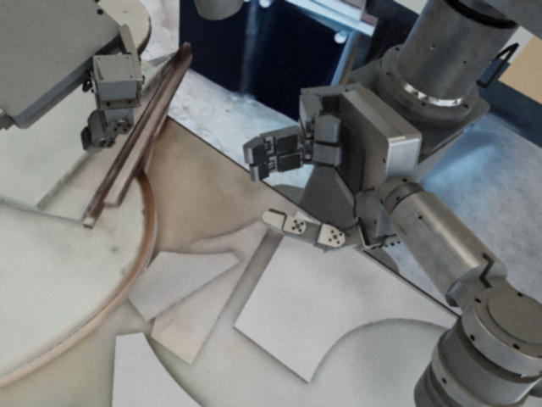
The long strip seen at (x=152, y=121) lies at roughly 58.3 centimetres from the camera.
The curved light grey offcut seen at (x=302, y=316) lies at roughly 51.0 centimetres from the camera.
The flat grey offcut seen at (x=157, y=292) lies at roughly 49.5 centimetres from the camera.
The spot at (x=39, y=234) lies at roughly 47.0 centimetres from the camera.
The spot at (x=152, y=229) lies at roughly 51.8 centimetres from the camera.
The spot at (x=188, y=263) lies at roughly 52.4 centimetres from the camera.
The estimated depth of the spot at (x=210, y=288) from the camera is 51.7 centimetres.
